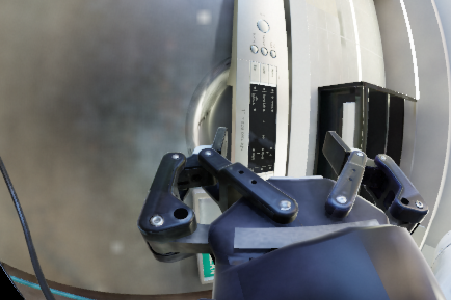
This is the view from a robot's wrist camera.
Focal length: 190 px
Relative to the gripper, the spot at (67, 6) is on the left.
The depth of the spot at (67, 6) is 15.6 cm.
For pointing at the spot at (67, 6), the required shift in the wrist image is up.
